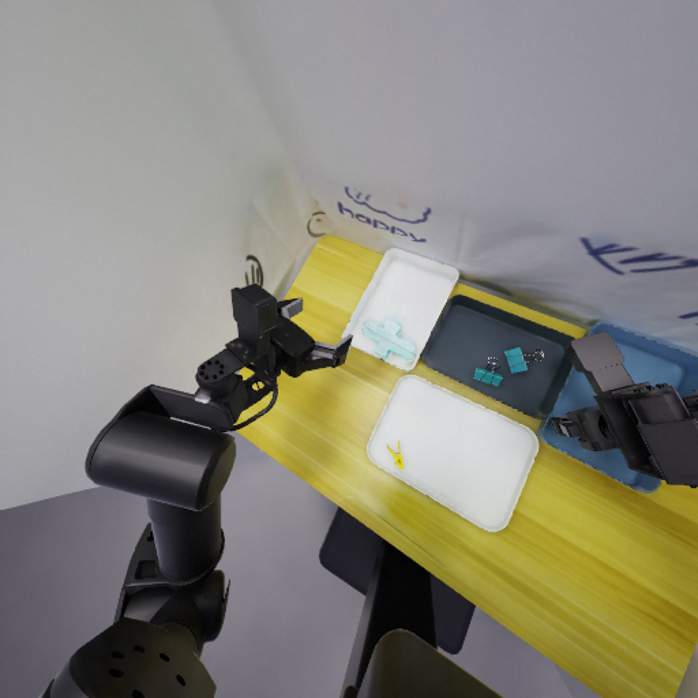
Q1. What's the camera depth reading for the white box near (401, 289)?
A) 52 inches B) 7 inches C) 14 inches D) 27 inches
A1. D

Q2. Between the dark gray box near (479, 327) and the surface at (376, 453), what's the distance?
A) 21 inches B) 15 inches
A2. B

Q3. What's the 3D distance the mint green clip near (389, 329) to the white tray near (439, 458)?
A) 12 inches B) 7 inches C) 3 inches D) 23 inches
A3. A

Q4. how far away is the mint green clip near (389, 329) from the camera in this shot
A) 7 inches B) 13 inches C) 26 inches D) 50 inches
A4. C

